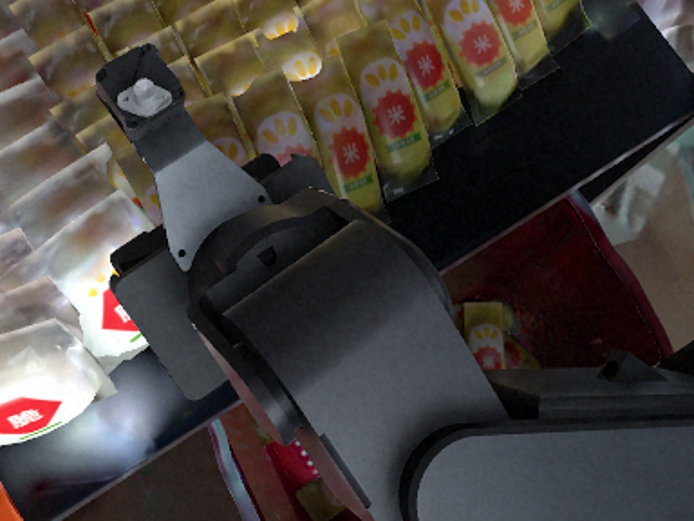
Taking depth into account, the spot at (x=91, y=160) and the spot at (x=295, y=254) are 22.2 cm apart.
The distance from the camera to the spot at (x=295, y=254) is 31.5 cm.
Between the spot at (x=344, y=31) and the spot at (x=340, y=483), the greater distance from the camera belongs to the spot at (x=344, y=31).
